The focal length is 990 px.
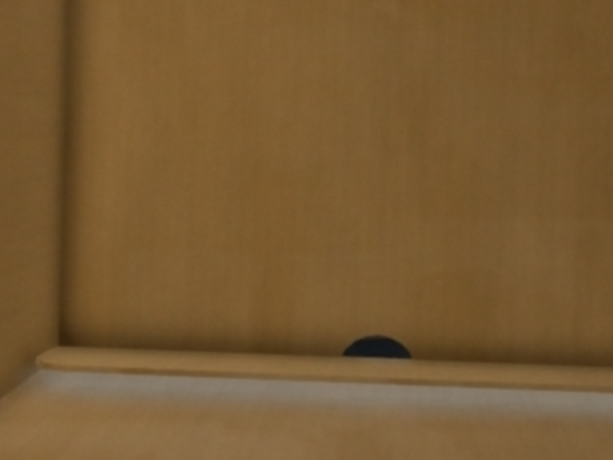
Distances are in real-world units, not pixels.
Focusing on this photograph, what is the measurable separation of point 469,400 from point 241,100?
0.099m

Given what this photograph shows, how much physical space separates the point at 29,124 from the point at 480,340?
13.1 centimetres

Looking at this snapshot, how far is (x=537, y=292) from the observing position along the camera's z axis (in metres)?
0.266

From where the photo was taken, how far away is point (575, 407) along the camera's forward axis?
0.784 ft

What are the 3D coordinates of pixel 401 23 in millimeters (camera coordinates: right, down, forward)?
(26, -56, 264)

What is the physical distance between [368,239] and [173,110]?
6.4cm

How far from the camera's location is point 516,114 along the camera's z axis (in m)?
0.264

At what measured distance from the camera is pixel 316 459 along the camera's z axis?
0.201 metres

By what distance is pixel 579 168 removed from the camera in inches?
10.37

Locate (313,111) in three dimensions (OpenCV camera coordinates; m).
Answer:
(0.002, -0.032, 0.268)

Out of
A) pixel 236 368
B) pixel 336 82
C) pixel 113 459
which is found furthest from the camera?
pixel 336 82

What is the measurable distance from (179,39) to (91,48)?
0.081 ft

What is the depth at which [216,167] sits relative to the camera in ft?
0.889

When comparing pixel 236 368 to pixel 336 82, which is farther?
pixel 336 82

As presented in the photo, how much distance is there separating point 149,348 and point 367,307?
61 millimetres

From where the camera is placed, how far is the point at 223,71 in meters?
0.269

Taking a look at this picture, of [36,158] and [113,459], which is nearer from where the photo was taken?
[113,459]

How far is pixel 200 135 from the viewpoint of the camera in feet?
0.888

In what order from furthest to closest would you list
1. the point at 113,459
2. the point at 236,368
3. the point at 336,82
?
the point at 336,82
the point at 236,368
the point at 113,459

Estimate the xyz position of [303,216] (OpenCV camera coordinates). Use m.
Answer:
(-0.001, -0.004, 0.270)

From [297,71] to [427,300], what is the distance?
72mm

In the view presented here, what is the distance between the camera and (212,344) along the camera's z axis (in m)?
0.274

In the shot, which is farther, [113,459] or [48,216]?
[48,216]
